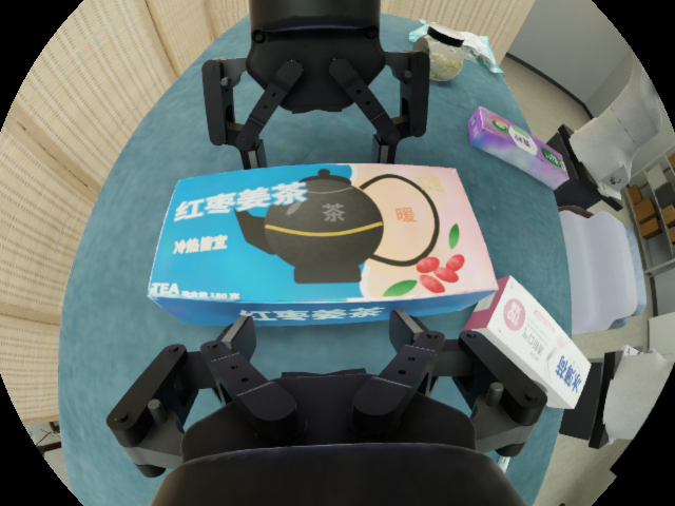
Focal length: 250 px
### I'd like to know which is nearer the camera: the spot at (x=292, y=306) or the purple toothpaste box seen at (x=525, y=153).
the spot at (x=292, y=306)

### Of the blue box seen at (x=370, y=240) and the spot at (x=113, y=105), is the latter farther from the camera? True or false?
true

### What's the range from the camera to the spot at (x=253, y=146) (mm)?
roughly 151 millimeters

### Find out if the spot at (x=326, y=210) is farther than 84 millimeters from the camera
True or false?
true

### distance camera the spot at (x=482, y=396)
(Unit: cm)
roughly 6.5 centimeters

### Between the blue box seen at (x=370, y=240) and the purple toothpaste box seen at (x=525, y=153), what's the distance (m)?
roughly 0.317 meters

